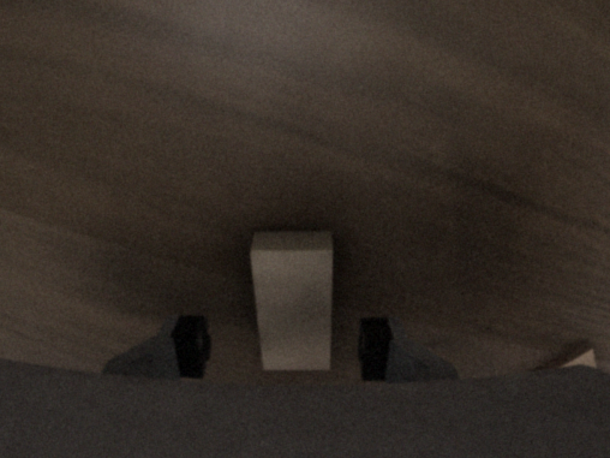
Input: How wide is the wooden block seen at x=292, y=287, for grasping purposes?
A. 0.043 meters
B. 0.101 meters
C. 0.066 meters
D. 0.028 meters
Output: D. 0.028 meters
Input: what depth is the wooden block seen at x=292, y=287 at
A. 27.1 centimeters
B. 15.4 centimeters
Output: B. 15.4 centimeters
